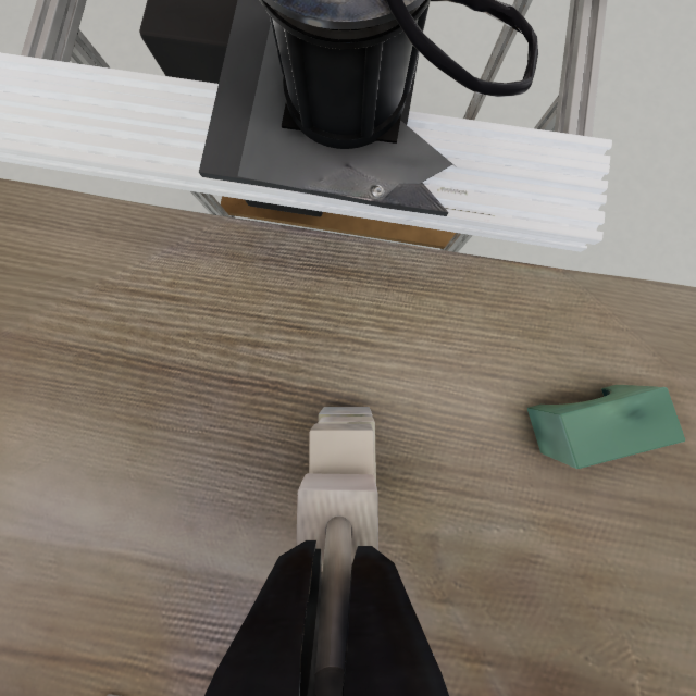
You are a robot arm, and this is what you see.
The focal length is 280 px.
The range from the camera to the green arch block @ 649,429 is 148mm.
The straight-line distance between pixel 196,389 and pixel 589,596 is 281mm.
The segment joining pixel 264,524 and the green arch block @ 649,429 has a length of 229mm.
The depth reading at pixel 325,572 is 82mm.
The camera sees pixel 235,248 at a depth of 192mm.
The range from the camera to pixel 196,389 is 185mm.
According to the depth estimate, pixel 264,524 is 177mm from the camera.
